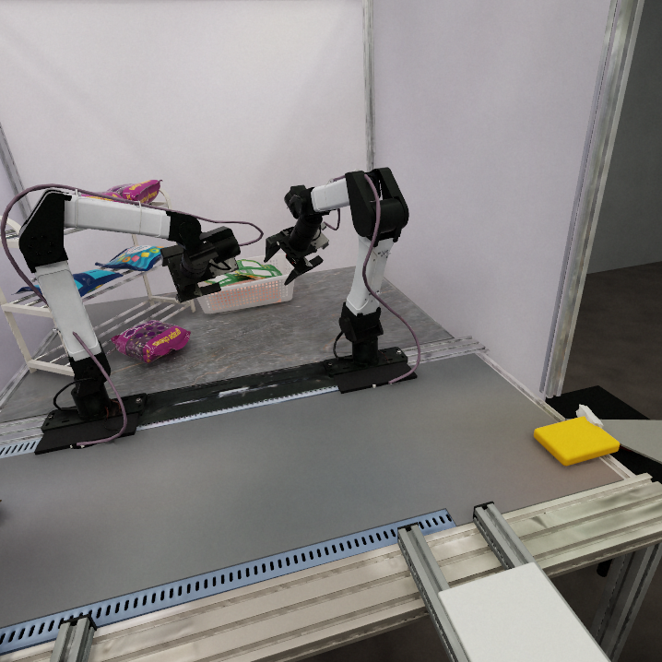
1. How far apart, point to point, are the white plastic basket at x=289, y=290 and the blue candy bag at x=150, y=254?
43.6cm.
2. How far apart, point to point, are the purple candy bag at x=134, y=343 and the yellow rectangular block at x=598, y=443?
104.2cm.
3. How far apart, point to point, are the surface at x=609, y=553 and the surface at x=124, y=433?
84.2cm.
